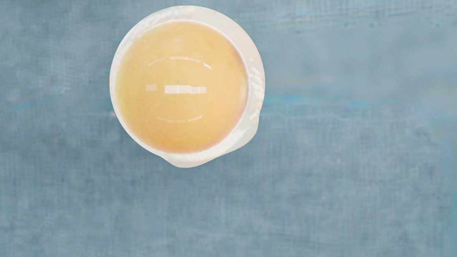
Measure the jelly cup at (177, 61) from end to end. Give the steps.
Actual size: about 9.2 cm
Endpoints: (156, 11), (218, 156)
Apparent size = sqrt((218 - 156)^2 + (156 - 11)^2) = 158 px
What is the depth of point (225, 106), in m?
0.16
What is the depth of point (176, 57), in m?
0.15
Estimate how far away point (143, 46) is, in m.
0.16
